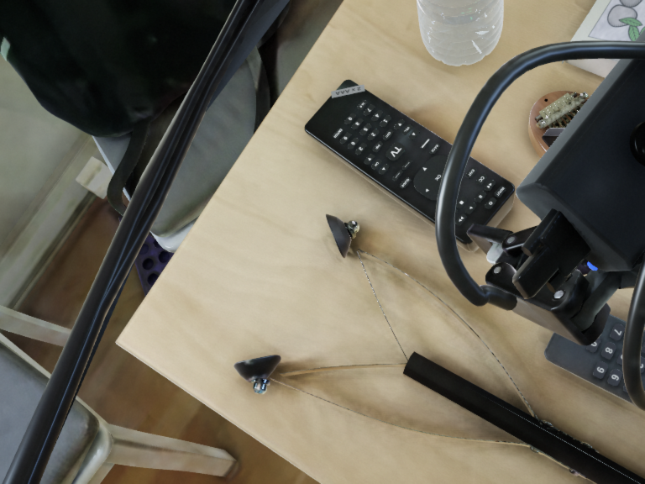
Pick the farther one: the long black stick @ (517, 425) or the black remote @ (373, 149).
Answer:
the black remote
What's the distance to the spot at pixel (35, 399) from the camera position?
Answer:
0.810 m
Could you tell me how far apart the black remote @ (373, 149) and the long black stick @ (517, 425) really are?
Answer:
0.215 m
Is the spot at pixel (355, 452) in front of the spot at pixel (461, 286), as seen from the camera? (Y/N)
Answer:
N
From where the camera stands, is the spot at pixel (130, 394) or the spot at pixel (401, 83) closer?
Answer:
the spot at pixel (401, 83)
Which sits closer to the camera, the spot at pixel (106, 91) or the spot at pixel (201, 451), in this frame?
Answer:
the spot at pixel (106, 91)
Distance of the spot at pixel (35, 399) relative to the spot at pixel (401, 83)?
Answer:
0.577 m
